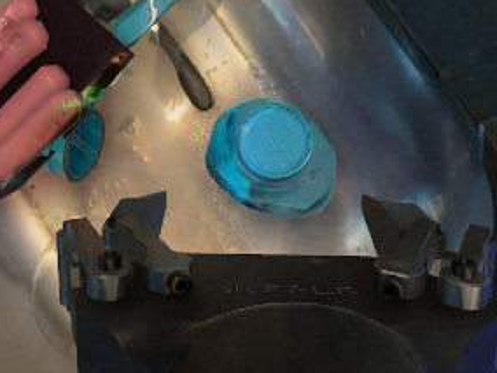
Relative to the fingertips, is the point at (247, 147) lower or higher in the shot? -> Higher
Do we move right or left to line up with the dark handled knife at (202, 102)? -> Left
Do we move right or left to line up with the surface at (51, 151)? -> Left
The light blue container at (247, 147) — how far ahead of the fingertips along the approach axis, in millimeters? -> About 117 mm
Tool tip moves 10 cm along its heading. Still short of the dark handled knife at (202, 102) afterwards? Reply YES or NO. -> YES
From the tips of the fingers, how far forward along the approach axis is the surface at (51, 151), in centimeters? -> About 16.0 cm
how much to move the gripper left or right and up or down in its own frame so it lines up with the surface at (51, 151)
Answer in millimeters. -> 147 mm left, 16 mm down
